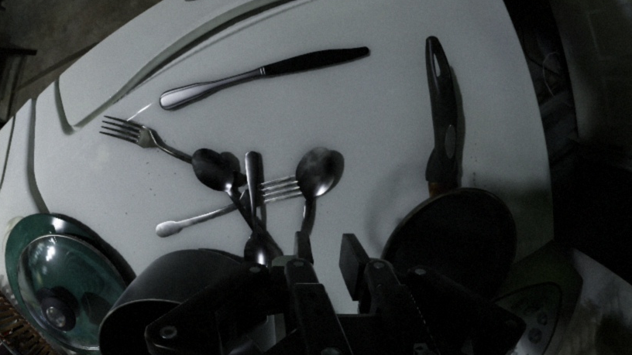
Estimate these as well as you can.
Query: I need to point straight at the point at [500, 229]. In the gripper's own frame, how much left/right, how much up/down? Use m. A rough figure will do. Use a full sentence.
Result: The alignment correction needed for the point at [500, 229] in the gripper's frame is 0.27 m to the right and 0.05 m down.
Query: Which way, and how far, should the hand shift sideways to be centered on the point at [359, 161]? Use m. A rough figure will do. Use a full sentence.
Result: In the left-right direction, the point at [359, 161] is displaced from the claw by 0.06 m to the right.
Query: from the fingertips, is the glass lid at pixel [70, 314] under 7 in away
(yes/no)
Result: no
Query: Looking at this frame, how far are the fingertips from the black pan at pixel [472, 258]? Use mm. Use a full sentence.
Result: The black pan at pixel [472, 258] is located 300 mm from the end effector's fingertips.
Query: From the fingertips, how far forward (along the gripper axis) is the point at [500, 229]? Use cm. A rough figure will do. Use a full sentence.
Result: In the pointing direction, the distance still to close between the jaws and the point at [500, 229] is 14 cm.
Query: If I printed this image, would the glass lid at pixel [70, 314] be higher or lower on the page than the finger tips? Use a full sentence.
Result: In the image, the glass lid at pixel [70, 314] appears lower than the finger tips.
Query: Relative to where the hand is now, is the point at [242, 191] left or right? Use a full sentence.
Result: The point at [242, 191] lies to the gripper's left.
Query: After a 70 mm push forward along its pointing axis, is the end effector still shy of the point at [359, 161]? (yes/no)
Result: yes
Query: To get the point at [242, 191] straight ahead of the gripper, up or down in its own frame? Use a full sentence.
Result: In the gripper's own frame, pointing straight at the point at [242, 191] requires the gripper to move down.
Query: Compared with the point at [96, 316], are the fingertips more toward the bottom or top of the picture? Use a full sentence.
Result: The fingertips are nearer the top of the picture than the point at [96, 316].
